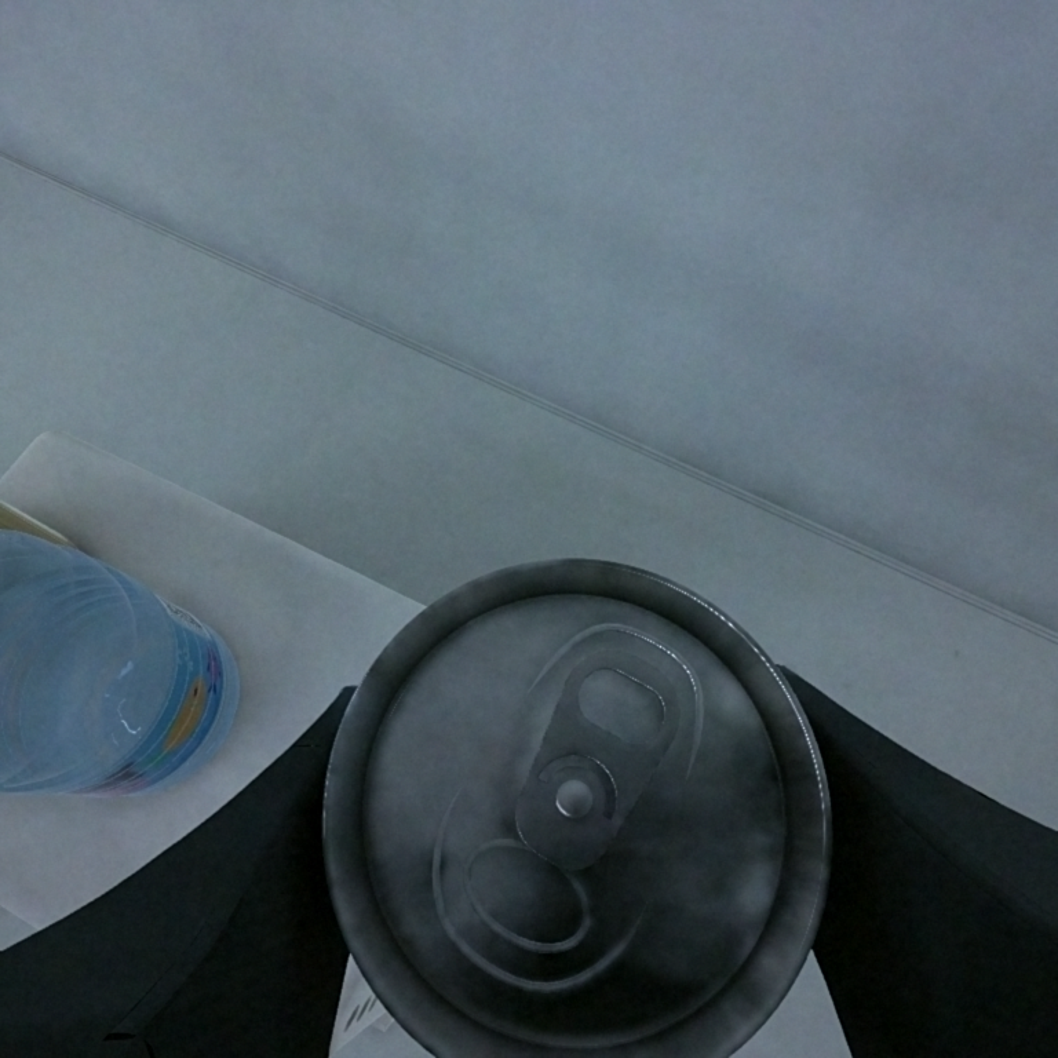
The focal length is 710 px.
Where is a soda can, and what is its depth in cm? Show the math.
Position in the image: (594, 743)
Edges: (322, 807), (830, 807)
Size in pixels = 830 − 322 = 508 px
Real size ≈ 5.5 cm
Depth = focal length × real size ÷ size in pixels = 710 × 5.5 ÷ 508 = 7.7 cm
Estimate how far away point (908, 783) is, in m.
0.078
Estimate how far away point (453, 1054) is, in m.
0.069
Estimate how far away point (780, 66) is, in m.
0.227
